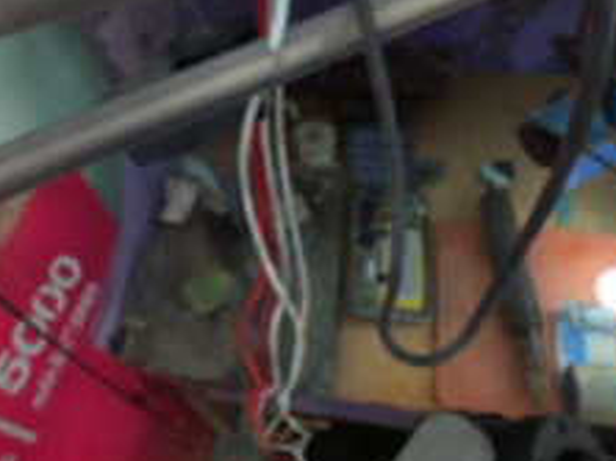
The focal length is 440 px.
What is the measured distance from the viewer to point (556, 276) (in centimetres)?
46.3

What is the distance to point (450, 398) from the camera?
397mm

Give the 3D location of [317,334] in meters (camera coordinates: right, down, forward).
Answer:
(0.004, 0.099, 0.404)

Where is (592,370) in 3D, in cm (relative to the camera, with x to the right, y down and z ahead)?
(23.3, 12.2, 39.5)

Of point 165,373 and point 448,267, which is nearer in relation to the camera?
point 165,373

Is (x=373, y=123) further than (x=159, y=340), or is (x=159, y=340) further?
(x=373, y=123)

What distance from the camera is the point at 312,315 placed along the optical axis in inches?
16.31

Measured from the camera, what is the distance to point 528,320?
1.329ft

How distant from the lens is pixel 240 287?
0.415 metres

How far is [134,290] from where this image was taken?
412 millimetres

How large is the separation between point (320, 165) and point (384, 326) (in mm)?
313

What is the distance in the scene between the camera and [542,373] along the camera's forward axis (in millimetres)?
384

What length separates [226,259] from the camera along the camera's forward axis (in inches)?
16.99

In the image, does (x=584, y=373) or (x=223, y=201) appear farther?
(x=223, y=201)

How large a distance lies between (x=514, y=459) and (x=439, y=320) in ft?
0.906

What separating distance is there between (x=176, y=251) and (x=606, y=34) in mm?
382

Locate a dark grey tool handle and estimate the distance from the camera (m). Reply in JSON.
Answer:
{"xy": [520, 329], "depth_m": 0.408}

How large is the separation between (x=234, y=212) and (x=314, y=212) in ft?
0.279
